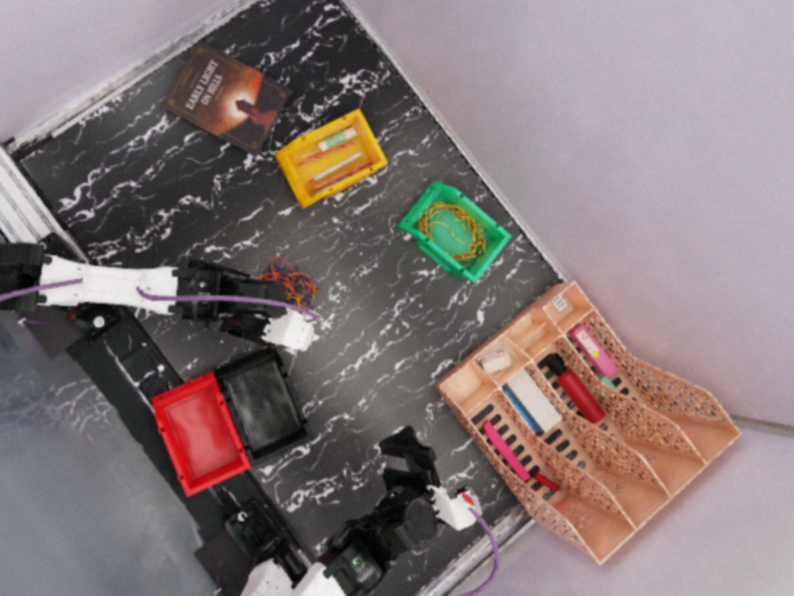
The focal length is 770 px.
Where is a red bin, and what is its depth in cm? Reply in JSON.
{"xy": [209, 424], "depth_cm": 143.0}
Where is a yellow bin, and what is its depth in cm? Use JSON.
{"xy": [354, 119], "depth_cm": 150.1}
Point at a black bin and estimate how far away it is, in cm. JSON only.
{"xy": [284, 421], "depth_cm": 145.0}
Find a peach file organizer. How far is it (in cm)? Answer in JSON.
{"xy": [606, 507], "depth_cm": 130.4}
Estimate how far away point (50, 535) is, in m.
1.372
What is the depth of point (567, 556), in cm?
136.1
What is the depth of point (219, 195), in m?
1.495
